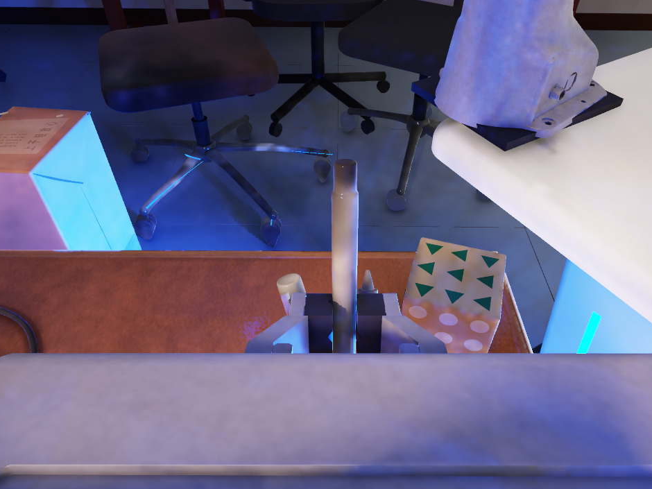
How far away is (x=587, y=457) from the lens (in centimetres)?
10.0

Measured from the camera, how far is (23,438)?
0.107 metres

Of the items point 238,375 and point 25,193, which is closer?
point 238,375

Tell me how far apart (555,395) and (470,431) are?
2.5 cm

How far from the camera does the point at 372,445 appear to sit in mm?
103

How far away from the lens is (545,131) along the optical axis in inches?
21.94

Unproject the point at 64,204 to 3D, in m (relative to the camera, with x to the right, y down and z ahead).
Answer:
(-0.255, -0.039, 0.494)

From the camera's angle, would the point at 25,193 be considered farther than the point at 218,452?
Yes

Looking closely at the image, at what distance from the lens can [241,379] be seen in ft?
0.400

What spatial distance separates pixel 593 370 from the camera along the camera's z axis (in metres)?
0.123

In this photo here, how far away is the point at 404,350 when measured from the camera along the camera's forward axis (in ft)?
0.473

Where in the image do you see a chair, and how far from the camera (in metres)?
(201, 60), 1.363 metres

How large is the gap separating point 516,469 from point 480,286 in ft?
0.698

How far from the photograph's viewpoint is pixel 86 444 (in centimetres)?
10.5

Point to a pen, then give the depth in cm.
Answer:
(342, 327), 17.7 cm

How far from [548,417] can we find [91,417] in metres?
0.103

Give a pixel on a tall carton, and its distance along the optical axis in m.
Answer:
(10, 177), 0.448 m

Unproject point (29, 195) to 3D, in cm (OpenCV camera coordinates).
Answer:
(-27.0, -4.4, 46.1)

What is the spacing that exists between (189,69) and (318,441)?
1368 millimetres

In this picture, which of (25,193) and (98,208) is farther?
(98,208)
